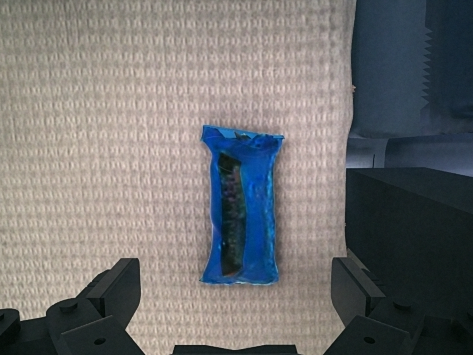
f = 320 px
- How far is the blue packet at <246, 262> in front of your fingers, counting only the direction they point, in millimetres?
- Around 78mm.
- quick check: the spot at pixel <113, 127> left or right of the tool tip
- Left.
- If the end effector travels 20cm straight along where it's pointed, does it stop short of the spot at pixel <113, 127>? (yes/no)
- No.
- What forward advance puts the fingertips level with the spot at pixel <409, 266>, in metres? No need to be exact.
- Around 0.21m.
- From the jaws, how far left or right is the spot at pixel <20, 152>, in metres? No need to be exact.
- 0.17m to the left.
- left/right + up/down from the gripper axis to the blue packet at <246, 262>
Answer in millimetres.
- 8mm to the right / 28mm down.
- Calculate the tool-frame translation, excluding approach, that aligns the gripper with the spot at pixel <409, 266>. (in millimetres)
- 196mm to the right / 87mm down.
